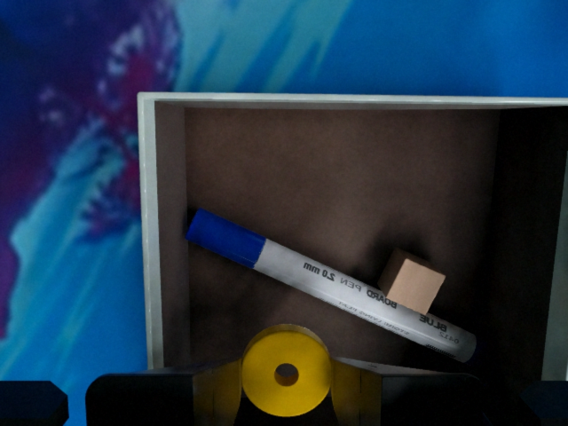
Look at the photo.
the yellow disc near [284, 345] / the wooden cube near [418, 291] distance ... 2.5 inches
proximity winner the spot at pixel [166, 141] vs the spot at pixel [268, 80] ... The spot at pixel [166, 141]
camera-to-wooden cube near [418, 291] distance ... 8.8 inches
the spot at pixel [456, 39] distance from lens ... 8.9 inches
the spot at pixel [327, 121] to the spot at pixel [268, 80] straight line ... 1.2 inches
Euclidean the spot at pixel [166, 141]–the spot at pixel [500, 150] ... 5.7 inches
distance from camera to the spot at pixel [500, 150] ... 9.1 inches
